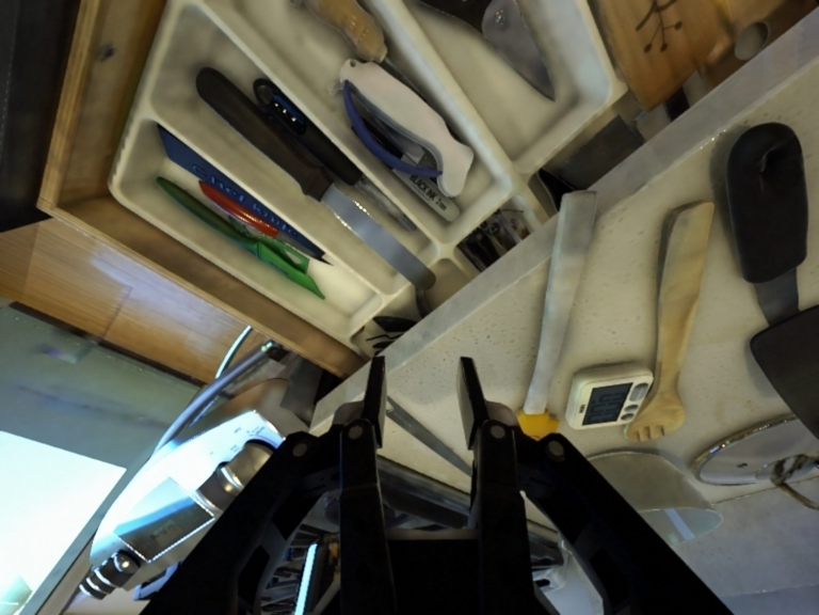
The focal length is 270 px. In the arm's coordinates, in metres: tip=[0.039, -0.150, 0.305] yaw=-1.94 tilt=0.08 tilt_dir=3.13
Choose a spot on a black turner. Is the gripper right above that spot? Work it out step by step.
Black turner: pixel (791, 333)
Going straight down, the gripper lands at: (410, 227)
Gap right in the picture: about 0.304 m
Gap up in the picture: about -0.035 m
Picture right, in the arm's axes = (cos(yaw), sin(yaw)) = (cos(-1.94), sin(-1.94)) = (-0.361, -0.933)
Picture up, in the arm's axes = (-sin(yaw), cos(yaw)) = (0.933, -0.361)
Move = gap right * picture right + gap up * picture up = 0.304 * (-0.361, -0.933) + (-0.035) * (0.933, -0.361) = (-0.142, -0.271) m
New position = tip + move = (0.039, -0.150) + (-0.142, -0.271) = (-0.103, -0.421) m
Distance to move = sqrt((-0.142)^2 + (-0.271)^2) = 0.306 m
Lined up (within 0.02 m)? 0.306 >= 0.02, so no
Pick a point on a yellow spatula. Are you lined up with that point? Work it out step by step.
Yellow spatula: pixel (538, 424)
Going straight down, the gripper lands at: (410, 227)
Gap right in the picture: about 0.128 m
Gap up in the picture: about -0.151 m
Picture right, in the arm's axes = (cos(yaw), sin(yaw)) = (cos(-1.94), sin(-1.94)) = (-0.361, -0.933)
Picture up, in the arm's axes = (-sin(yaw), cos(yaw)) = (0.933, -0.361)
Move = gap right * picture right + gap up * picture up = 0.128 * (-0.361, -0.933) + (-0.151) * (0.933, -0.361) = (-0.187, -0.065) m
New position = tip + move = (0.039, -0.150) + (-0.187, -0.065) = (-0.148, -0.215) m
Distance to move = sqrt((-0.187)^2 + (-0.065)^2) = 0.198 m
Lined up (within 0.02 m)? 0.198 >= 0.02, so no
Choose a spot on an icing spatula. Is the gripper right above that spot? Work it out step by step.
Icing spatula: pixel (217, 98)
Going straight down, the gripper lands at: (410, 227)
Gap right in the picture: about -0.168 m
Gap up in the picture: about 0.119 m
Picture right, in the arm's axes = (cos(yaw), sin(yaw)) = (cos(-1.94), sin(-1.94)) = (-0.361, -0.933)
Picture up, in the arm's axes = (-sin(yaw), cos(yaw)) = (0.933, -0.361)
Move = gap right * picture right + gap up * picture up = -0.168 * (-0.361, -0.933) + 0.119 * (0.933, -0.361) = (0.172, 0.114) m
New position = tip + move = (0.039, -0.150) + (0.172, 0.114) = (0.211, -0.036) m
Distance to move = sqrt(0.172^2 + 0.114^2) = 0.206 m
Lined up (within 0.02 m)? 0.206 >= 0.02, so no
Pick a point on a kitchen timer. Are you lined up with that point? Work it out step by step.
Kitchen timer: pixel (601, 404)
Going straight down, the gripper lands at: (410, 227)
Gap right in the picture: about 0.177 m
Gap up in the picture: about -0.113 m
Picture right, in the arm's axes = (cos(yaw), sin(yaw)) = (cos(-1.94), sin(-1.94)) = (-0.361, -0.933)
Picture up, in the arm's axes = (-sin(yaw), cos(yaw)) = (0.933, -0.361)
Move = gap right * picture right + gap up * picture up = 0.177 * (-0.361, -0.933) + (-0.113) * (0.933, -0.361) = (-0.169, -0.124) m
New position = tip + move = (0.039, -0.150) + (-0.169, -0.124) = (-0.130, -0.274) m
Distance to move = sqrt((-0.169)^2 + (-0.124)^2) = 0.210 m
Lined up (within 0.02 m)? 0.210 >= 0.02, so no
